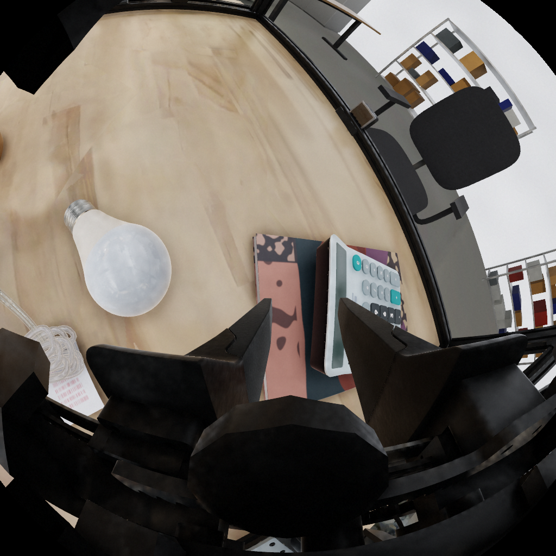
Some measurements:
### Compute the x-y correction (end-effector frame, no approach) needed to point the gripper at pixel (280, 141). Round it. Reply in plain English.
2cm left and 11cm up in the tool frame.

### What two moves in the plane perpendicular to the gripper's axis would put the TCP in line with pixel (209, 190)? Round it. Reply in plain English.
Jog 8cm left and 5cm up.

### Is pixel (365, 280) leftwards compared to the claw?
no

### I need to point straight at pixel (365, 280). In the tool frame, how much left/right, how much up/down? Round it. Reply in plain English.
Move 7cm right and 3cm down.

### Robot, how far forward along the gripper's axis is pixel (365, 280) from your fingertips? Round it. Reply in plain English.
Pixel (365, 280): 11cm.

